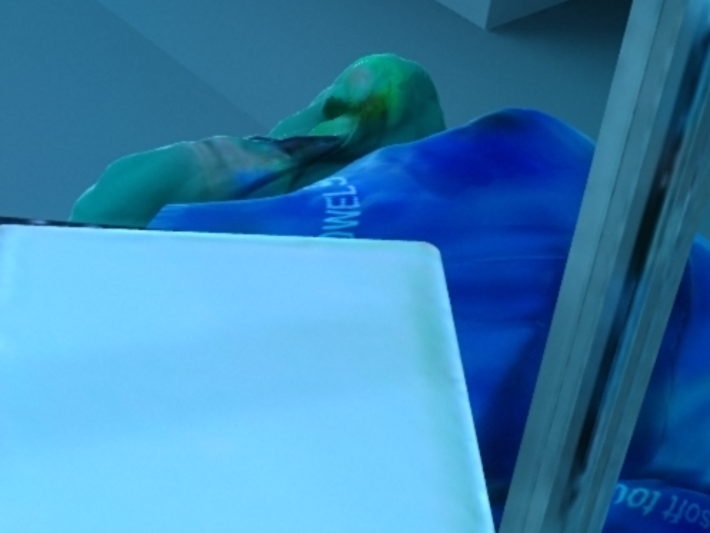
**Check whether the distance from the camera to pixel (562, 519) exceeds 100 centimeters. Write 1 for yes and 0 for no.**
0

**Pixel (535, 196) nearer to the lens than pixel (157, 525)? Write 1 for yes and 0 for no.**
0

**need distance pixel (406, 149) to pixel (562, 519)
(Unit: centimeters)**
The distance from pixel (406, 149) to pixel (562, 519) is 24.4 centimeters.

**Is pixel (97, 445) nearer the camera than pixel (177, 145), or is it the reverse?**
Between pixel (97, 445) and pixel (177, 145), the lens is nearest to pixel (97, 445).

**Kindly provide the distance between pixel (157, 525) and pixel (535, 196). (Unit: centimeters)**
Measured in 3D, the distance from pixel (157, 525) to pixel (535, 196) is 31.8 centimeters.

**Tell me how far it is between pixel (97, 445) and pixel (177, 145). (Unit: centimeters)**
A string stretched from pixel (97, 445) to pixel (177, 145) would measure 35.1 centimeters.

